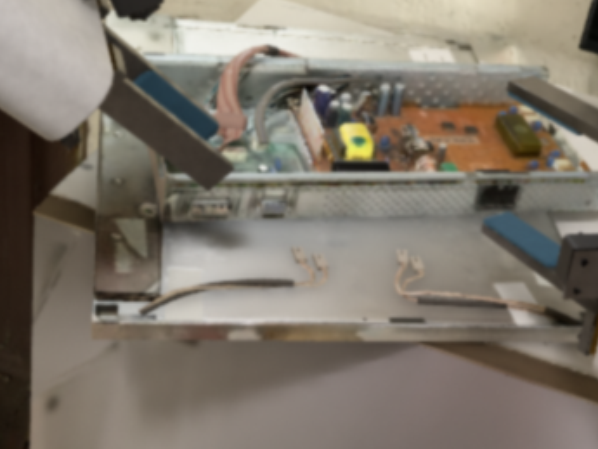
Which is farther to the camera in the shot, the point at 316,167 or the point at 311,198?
the point at 316,167

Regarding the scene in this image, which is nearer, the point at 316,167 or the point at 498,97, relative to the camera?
the point at 316,167

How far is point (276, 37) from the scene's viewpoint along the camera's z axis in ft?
3.073

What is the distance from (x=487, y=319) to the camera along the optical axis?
681mm

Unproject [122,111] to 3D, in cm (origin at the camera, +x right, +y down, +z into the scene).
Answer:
(-8.7, -5.6, 58.1)

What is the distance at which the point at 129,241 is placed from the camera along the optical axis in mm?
692

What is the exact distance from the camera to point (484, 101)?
0.872 meters

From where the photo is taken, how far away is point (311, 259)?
2.323 ft

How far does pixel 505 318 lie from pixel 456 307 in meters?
0.030

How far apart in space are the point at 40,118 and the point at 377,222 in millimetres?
289

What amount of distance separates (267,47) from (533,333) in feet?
0.934

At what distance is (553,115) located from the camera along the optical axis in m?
0.574

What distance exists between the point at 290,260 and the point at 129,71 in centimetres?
15.6

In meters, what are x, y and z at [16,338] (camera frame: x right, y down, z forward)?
(-0.401, 0.164, 1.691)

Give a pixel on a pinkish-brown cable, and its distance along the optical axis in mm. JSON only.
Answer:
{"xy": [227, 129], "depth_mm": 764}

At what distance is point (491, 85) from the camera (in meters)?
0.864

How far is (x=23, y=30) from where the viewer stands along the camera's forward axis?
489 mm
